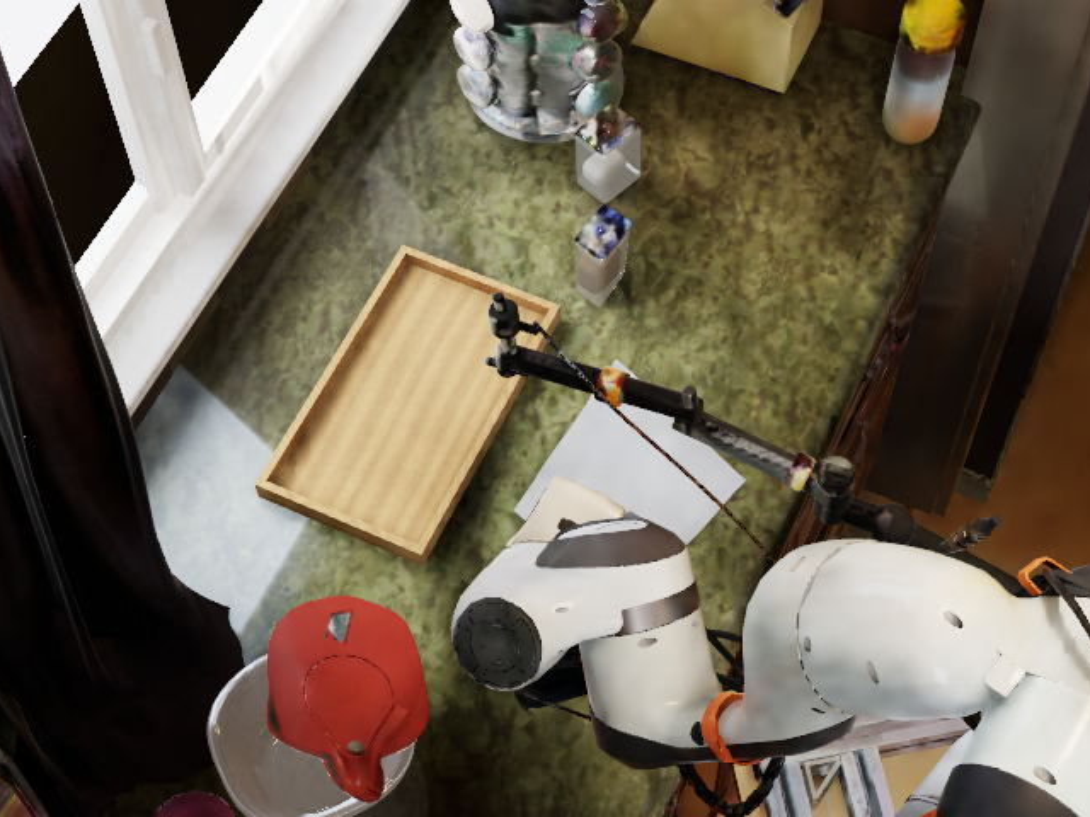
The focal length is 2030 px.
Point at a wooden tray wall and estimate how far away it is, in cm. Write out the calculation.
Position in the image: (290, 499)
Opposite edges: (262, 488), (413, 552)
Size in the image = √((413 - 262)² + (552 - 488)²) = 164 px
Real size ≈ 16.4 cm
Depth = focal length × real size / size in the image = 2030 × 16.4 / 164 = 203.0 cm
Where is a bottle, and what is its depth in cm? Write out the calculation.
Position in the image: (910, 82)
Opposite edges: (887, 87), (943, 99)
Size in the image = √((943 - 887)² + (99 - 87)²) = 57 px
Real size ≈ 6.0 cm
Depth = focal length × real size / size in the image = 2030 × 6.0 / 57 = 213.7 cm
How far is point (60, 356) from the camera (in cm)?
163.1
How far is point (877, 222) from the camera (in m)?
2.136
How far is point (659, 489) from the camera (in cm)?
197.4
